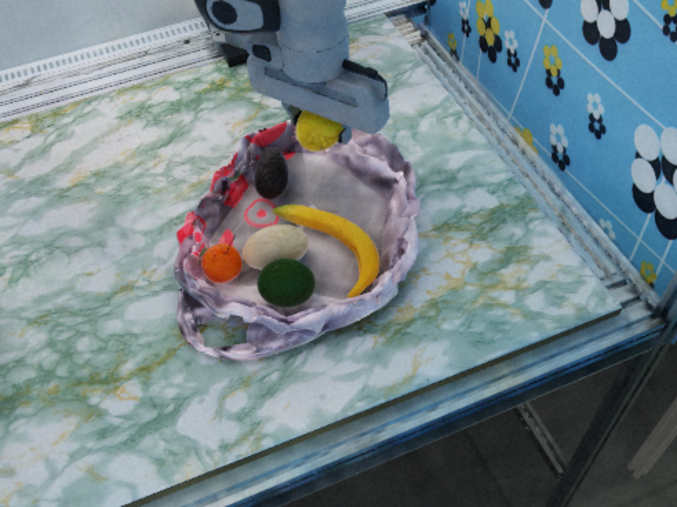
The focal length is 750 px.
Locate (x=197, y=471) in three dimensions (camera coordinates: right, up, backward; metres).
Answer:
(-0.159, -0.246, -0.848)

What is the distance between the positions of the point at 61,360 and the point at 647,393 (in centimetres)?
132.8

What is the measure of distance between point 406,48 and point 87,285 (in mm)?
674

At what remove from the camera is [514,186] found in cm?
110.4

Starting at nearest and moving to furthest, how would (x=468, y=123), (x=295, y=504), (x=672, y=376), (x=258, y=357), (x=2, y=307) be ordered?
(x=258, y=357) < (x=2, y=307) < (x=468, y=123) < (x=295, y=504) < (x=672, y=376)

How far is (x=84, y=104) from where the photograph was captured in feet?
4.07

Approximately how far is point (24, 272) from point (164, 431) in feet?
1.08

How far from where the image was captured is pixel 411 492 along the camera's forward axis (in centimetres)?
160.0

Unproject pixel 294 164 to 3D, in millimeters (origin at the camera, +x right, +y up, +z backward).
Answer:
(-67, 134, -1137)

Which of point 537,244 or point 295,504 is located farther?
point 295,504

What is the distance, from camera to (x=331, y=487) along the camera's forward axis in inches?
63.42

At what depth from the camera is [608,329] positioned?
96.9cm

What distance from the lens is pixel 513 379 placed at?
3.049 feet

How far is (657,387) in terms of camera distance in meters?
1.74

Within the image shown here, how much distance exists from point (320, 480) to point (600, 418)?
1.781 feet

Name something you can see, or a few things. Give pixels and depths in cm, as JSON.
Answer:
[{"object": "orange fruit", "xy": [225, 265], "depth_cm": 97.3}, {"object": "dark avocado", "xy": [273, 188], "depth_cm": 106.3}, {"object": "beige fruit", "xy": [270, 250], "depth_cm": 96.9}, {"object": "yellow lemon", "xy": [310, 138], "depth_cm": 101.6}, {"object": "yellow banana", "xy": [368, 251], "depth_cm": 99.9}, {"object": "deep green fruit", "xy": [294, 277], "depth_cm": 94.3}]

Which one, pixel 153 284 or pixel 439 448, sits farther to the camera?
pixel 439 448

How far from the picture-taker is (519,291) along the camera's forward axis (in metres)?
0.99
